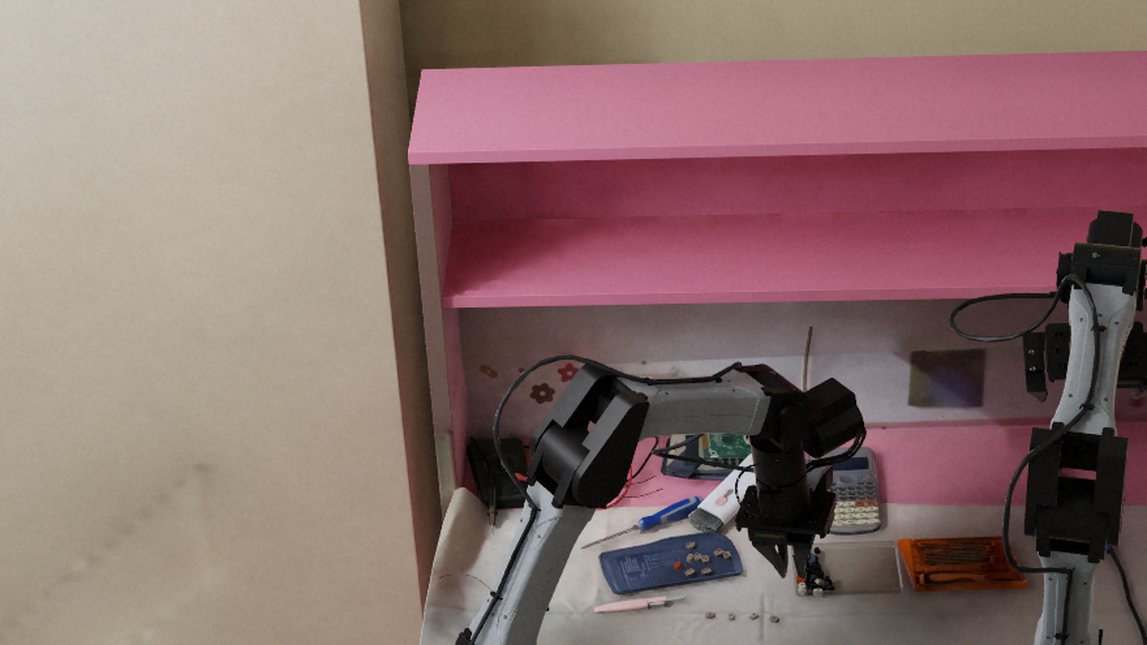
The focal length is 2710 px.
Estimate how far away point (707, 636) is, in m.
3.09
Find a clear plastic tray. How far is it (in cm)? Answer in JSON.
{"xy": [875, 575], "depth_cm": 315.7}
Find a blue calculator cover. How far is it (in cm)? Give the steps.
Pixel: (652, 573)
Edge pixels: (602, 572), (737, 551)
Size in the image = √((737 - 602)² + (572 - 551)²) = 137 px
Actual size ≈ 16.3 cm
Distance from the camera = focal length · actual size / size in the image = 2710 · 16.3 / 137 = 322.4 cm
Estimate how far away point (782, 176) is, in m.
3.20
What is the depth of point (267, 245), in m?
3.37
